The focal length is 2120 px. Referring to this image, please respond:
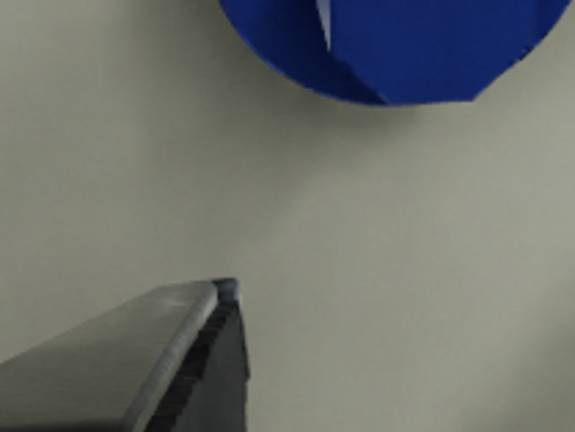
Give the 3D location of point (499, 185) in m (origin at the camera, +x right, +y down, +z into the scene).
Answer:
(0.015, -0.002, 0.149)

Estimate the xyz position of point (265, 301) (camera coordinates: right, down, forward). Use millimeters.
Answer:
(-2, 6, 152)

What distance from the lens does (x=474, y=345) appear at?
0.156 m

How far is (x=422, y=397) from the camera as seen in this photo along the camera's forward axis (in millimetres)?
157

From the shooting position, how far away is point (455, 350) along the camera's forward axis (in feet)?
0.510

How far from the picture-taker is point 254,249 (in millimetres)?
150

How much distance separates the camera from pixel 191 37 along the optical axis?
0.142 metres

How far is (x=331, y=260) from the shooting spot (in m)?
0.151

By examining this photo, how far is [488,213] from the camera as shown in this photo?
0.150 metres

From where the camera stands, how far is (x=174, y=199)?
14.8 cm

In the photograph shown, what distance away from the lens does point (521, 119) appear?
0.483ft

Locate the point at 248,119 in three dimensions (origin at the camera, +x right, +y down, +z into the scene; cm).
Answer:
(-0.3, -0.7, 14.5)
